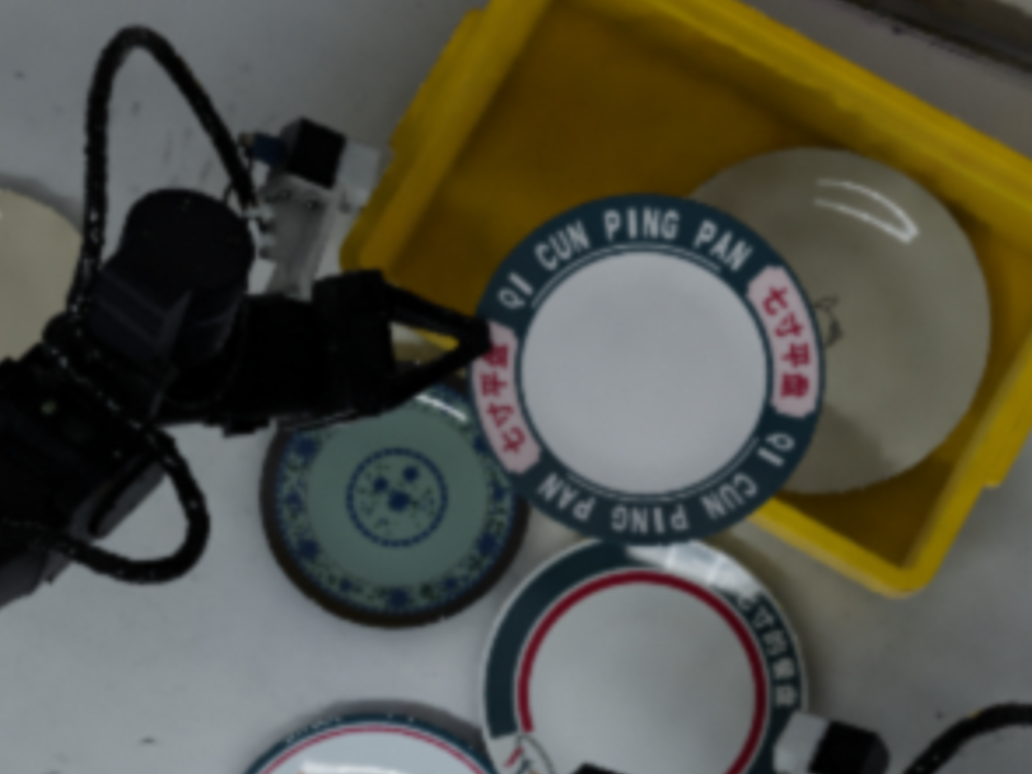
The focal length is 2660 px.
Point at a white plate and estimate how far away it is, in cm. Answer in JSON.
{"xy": [673, 316], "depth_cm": 137.3}
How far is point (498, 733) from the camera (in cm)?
147.2
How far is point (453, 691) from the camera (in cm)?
149.6
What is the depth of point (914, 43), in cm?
157.2
